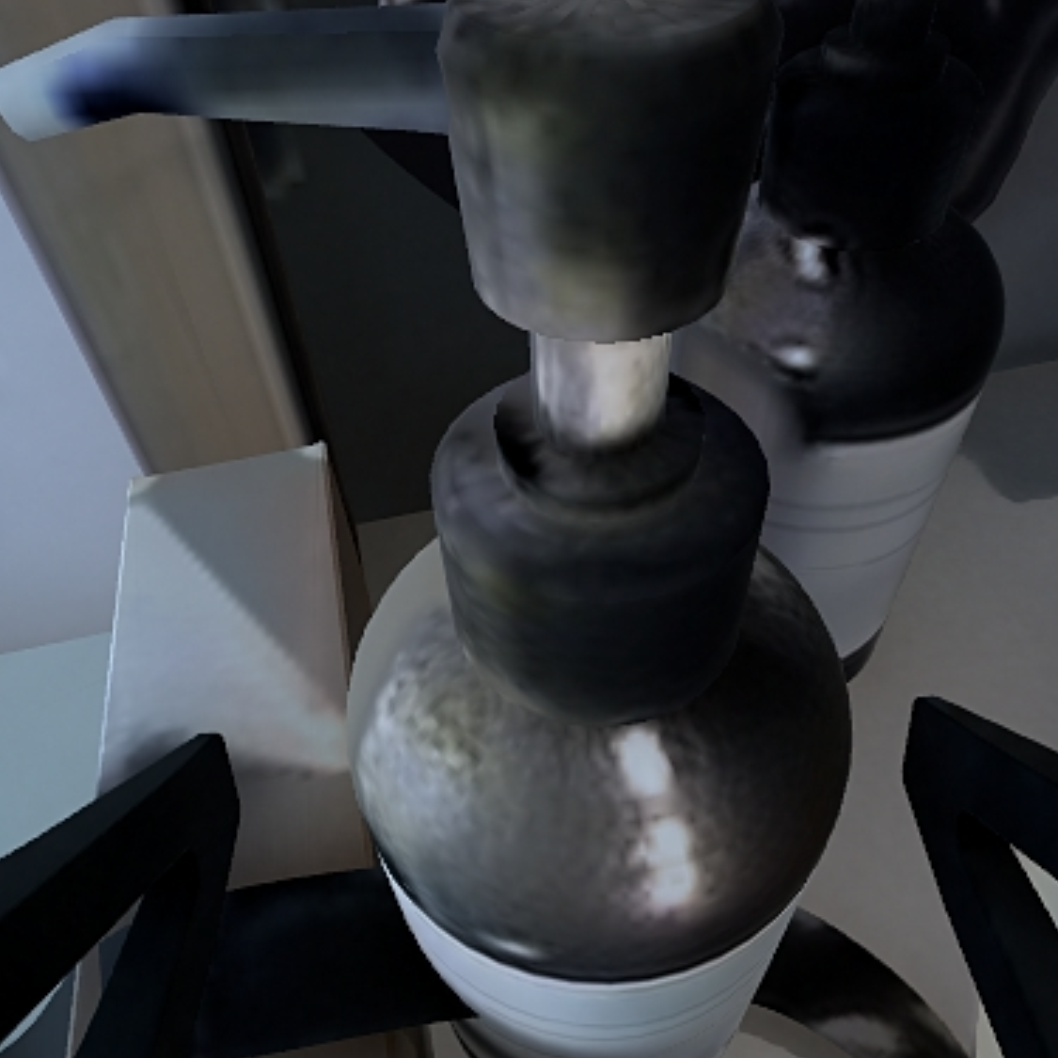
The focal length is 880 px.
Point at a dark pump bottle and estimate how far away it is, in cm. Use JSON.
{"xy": [624, 952], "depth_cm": 8.6}
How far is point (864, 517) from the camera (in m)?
0.16
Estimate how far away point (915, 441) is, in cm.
15.0
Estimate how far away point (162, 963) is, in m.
0.10
